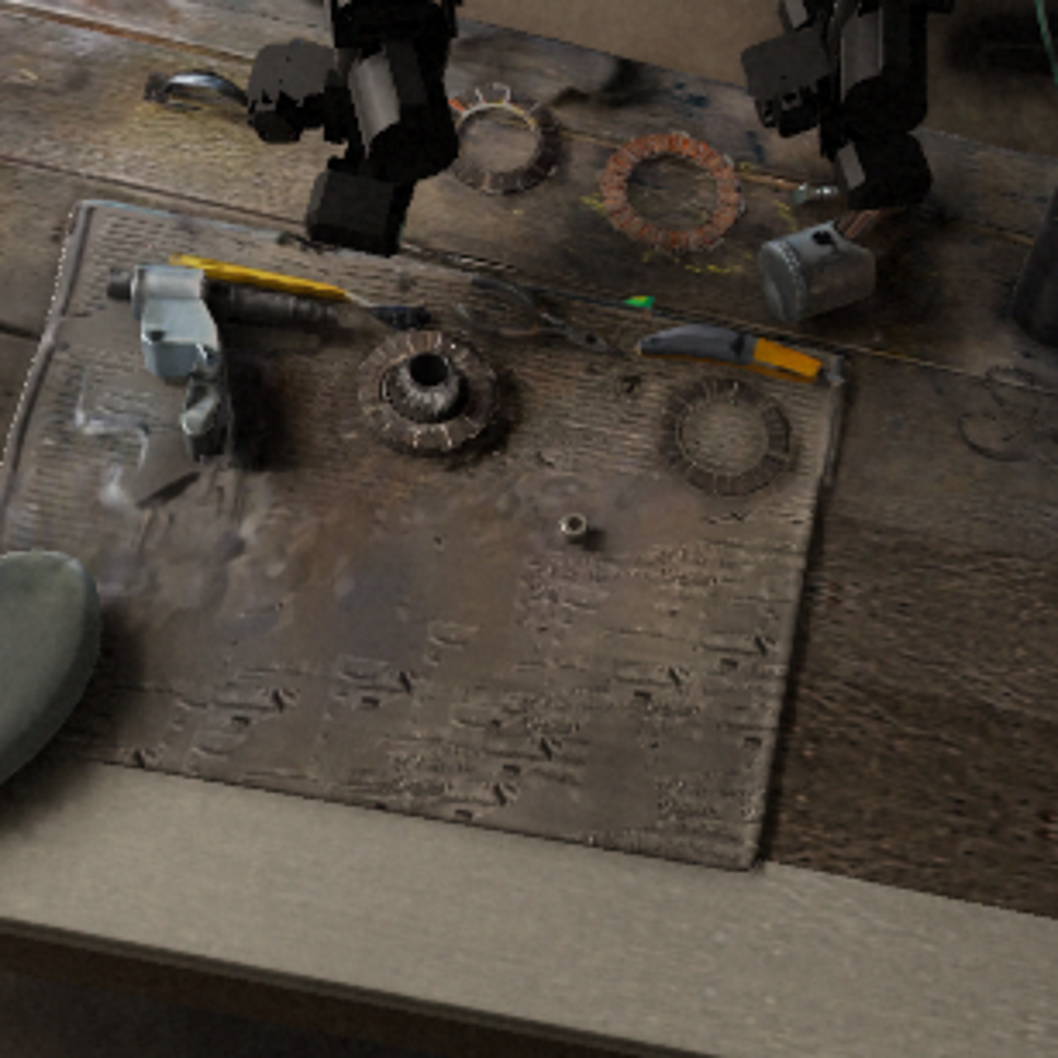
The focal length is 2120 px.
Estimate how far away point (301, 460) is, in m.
1.459
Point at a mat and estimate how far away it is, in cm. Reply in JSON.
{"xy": [608, 735], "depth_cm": 141.7}
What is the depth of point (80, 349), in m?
1.463
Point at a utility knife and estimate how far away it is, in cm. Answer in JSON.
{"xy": [746, 356], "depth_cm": 153.5}
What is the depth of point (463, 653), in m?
1.423
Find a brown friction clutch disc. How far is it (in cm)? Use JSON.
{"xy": [718, 225], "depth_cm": 159.2}
